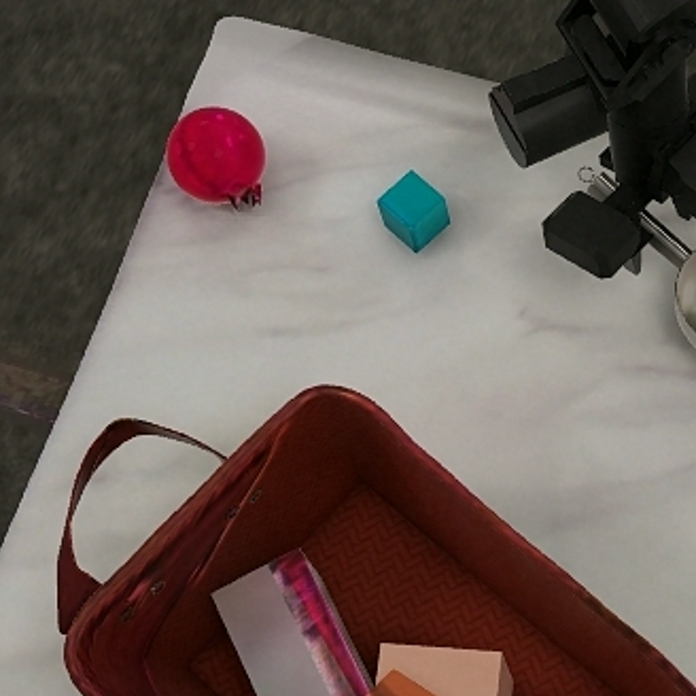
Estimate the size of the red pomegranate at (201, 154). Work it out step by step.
Physical span ≈ 7.9 cm
Opposite edges: (165, 149), (264, 163)
Span in the image = √((264 − 165)² + (163 − 149)²) = 100 px
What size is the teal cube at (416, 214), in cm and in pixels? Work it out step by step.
Physical span ≈ 5.5 cm
Opposite edges: (390, 188), (437, 235)
Span in the image = √((437 − 390)² + (235 − 188)²) = 66 px
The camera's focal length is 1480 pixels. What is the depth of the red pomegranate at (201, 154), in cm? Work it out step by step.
Distance = focal length × physical span / span in the image = 1480 × 7.9 / 100 = 116.9 cm
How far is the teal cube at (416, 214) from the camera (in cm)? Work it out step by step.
Distance = focal length × physical span / span in the image = 1480 × 5.5 / 66 = 123.3 cm
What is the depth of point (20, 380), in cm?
199.1
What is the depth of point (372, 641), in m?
1.071
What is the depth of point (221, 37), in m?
1.317
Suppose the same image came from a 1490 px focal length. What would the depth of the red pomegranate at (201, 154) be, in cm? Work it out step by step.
Distance = focal length × physical span / span in the image = 1490 × 7.9 / 100 = 117.7 cm
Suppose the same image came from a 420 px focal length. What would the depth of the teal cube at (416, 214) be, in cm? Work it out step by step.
Distance = focal length × physical span / span in the image = 420 × 5.5 / 66 = 35.0 cm
